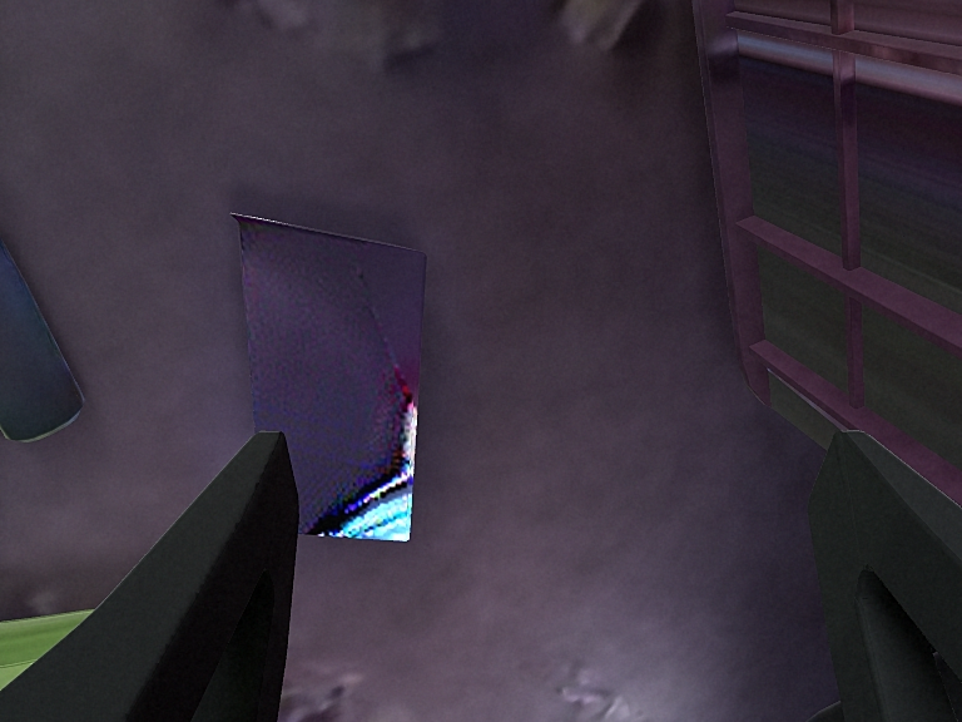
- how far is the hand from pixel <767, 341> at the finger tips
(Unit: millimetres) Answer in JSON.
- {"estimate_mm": 192}
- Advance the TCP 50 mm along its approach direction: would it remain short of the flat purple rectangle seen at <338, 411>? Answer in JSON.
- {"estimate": true}
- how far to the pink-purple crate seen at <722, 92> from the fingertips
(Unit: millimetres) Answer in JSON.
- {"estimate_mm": 167}
